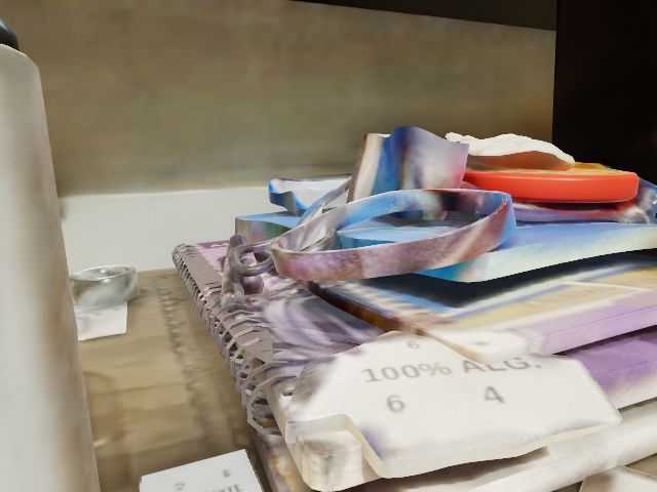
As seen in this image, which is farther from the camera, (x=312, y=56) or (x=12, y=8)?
(x=312, y=56)

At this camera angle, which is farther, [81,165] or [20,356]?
[81,165]

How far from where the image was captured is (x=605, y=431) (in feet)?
0.390

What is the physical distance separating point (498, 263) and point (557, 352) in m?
0.028

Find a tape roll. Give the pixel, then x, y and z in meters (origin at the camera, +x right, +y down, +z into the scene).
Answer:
(91, 283), at (-0.131, 0.021, 0.258)

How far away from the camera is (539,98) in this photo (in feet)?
2.711

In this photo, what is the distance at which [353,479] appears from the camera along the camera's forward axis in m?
0.094

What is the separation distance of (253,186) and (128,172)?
0.154 m

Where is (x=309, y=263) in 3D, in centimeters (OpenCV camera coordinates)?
(-0.5, 0.5, 13.2)

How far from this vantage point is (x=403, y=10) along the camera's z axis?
26.73 inches

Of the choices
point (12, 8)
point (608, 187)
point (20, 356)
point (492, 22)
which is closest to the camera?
point (20, 356)

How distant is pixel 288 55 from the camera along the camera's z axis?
62.3cm

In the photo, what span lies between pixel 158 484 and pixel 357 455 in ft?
0.178

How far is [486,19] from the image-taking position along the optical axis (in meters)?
0.738

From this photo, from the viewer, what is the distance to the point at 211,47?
58.0 cm

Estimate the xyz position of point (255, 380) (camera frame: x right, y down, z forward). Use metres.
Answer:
(-0.024, 0.044, 0.152)

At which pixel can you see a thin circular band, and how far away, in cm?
[382,264], 12.3 cm

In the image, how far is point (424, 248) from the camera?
121 millimetres

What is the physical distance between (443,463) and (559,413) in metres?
0.027
